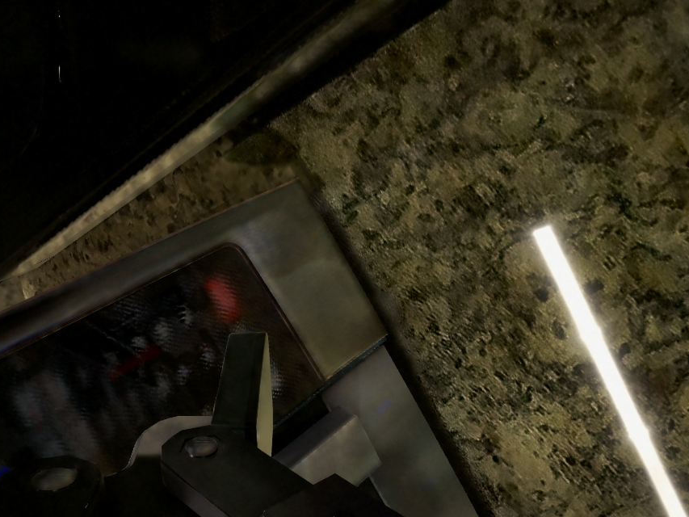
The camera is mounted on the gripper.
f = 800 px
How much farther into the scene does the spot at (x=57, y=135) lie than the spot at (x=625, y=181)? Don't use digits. six inches
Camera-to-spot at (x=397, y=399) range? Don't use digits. sixteen inches
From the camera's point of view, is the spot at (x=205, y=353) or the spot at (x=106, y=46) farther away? the spot at (x=106, y=46)
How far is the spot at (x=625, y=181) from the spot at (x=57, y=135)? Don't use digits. thirteen inches
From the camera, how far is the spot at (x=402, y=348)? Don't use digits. eighteen inches
